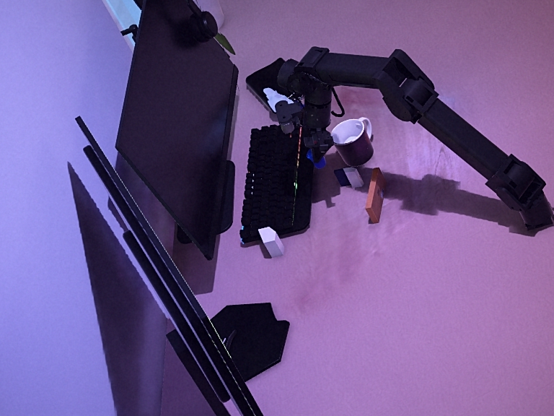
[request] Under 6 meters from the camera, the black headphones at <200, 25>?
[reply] Yes
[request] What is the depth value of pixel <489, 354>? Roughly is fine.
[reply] 3.9 meters
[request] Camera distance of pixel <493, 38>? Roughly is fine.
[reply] 4.6 meters
